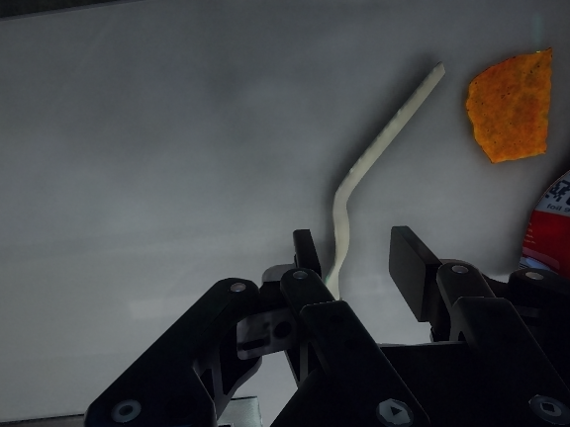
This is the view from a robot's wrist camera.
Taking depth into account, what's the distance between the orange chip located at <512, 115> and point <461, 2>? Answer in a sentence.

They're about 2.0 in apart.

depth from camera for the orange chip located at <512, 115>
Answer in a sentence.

The orange chip located at <512, 115> sits about 7.0 in away.

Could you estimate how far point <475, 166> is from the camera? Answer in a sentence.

It's roughly 7.3 in from the lens.

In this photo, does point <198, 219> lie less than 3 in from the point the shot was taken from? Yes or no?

No.

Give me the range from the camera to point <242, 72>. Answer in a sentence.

I'd say 6.6 in.

